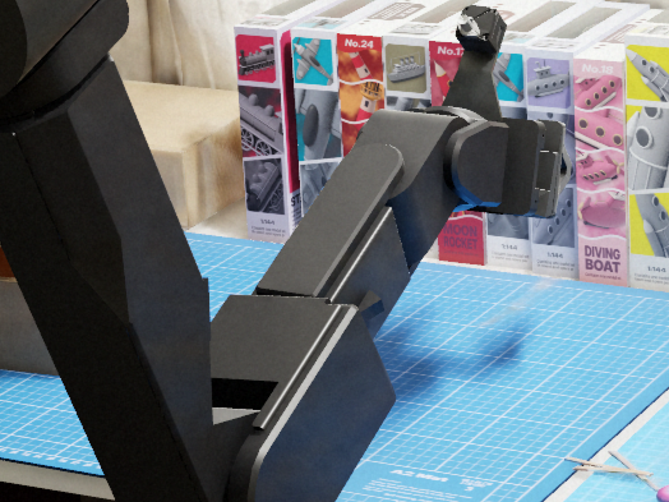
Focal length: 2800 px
<question>Less than 230 cm from the camera: is that where the light blue cutting mat located at (619, 500) is?</question>
<answer>yep</answer>
<question>What is the distance between the camera and the olive grey figure box located at (411, 81)? No need to be exact.</question>
<answer>approximately 217 cm</answer>
<question>What's the distance between point (388, 294) and point (433, 489)? No need to be exact.</question>
<answer>approximately 13 cm</answer>
<question>Estimate the distance that separates the light blue cutting mat located at (619, 500) and the teal figure box located at (323, 120). No need to be exact.</question>
<answer>approximately 57 cm</answer>
<question>What's the depth to the pink figure box located at (598, 153)? No need to be exact.</question>
<answer>approximately 210 cm</answer>
<question>Need the farther of point (433, 489) and the teal figure box located at (323, 120) from the camera.</question>
<answer>the teal figure box located at (323, 120)</answer>
<question>Using depth, how far is the olive grey figure box located at (411, 81) from the pink figure box located at (598, 153)? No need to be exact.</question>
<answer>approximately 17 cm</answer>
<question>Of the two, point (226, 95) and point (378, 302), which is closest to the camera?</question>
<answer>point (378, 302)</answer>
